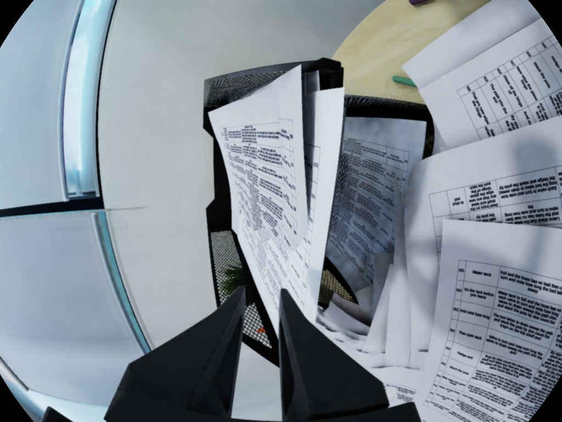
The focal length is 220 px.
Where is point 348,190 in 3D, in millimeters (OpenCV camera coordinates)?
(91, -27, 294)

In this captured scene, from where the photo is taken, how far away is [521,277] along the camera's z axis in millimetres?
79

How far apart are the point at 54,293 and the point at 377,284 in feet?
2.934

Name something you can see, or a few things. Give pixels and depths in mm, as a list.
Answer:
- white printed sheet (260, 155): 190 mm

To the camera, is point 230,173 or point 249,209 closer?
point 249,209

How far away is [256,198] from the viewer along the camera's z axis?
0.228 meters

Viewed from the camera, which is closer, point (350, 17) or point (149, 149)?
point (149, 149)

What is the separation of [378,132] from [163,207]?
1.670ft

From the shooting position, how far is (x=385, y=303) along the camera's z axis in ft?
0.623

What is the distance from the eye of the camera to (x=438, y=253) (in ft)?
0.472

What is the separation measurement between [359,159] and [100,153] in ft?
1.868

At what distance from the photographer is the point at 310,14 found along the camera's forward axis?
476mm

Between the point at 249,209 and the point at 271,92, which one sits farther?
the point at 249,209

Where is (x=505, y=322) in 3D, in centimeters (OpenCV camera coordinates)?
(15.4, 7.6, 8.3)

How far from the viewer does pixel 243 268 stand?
328mm

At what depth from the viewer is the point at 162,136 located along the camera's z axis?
464 mm

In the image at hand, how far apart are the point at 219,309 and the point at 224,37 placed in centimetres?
60.6

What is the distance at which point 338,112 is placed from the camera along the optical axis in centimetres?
8.9
